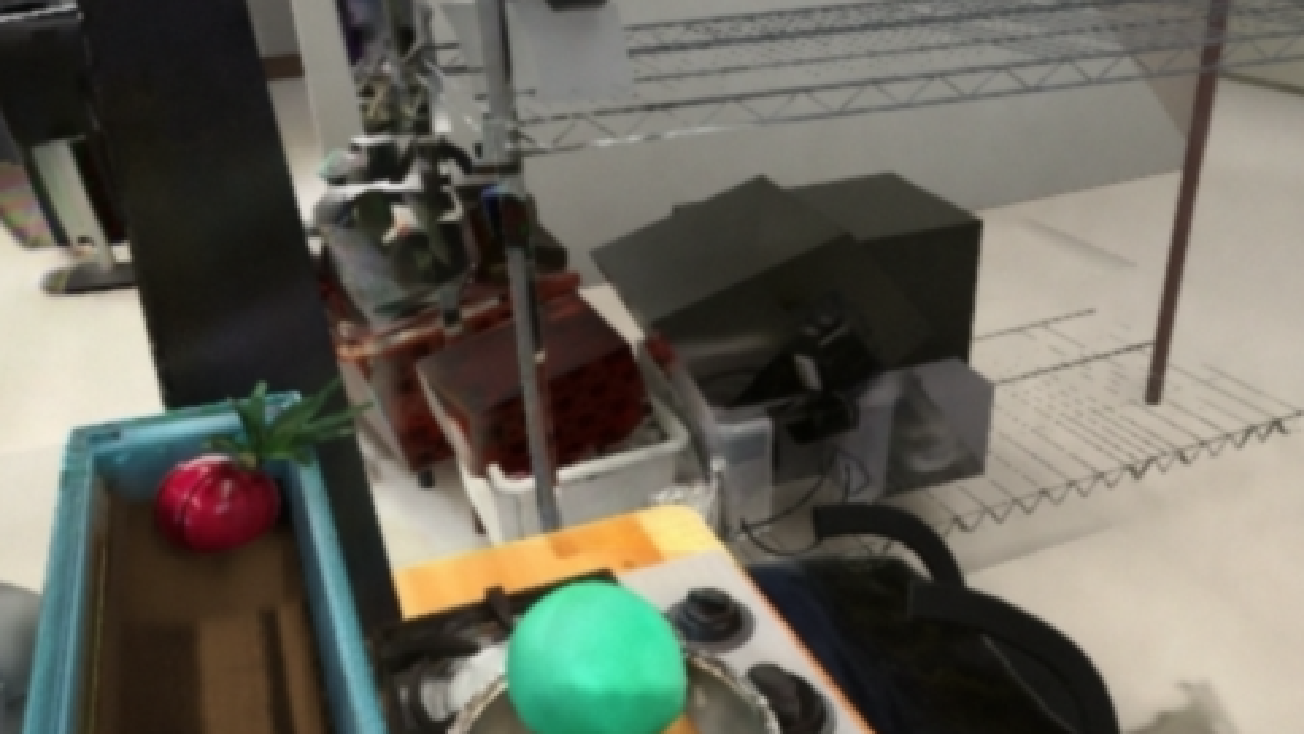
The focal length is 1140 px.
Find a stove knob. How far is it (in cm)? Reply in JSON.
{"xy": [716, 619], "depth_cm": 60.1}
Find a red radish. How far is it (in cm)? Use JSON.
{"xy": [247, 495], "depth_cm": 49.1}
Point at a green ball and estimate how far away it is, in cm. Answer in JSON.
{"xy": [573, 694], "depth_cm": 38.0}
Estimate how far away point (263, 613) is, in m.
0.453
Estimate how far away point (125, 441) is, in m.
0.517
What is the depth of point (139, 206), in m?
0.503
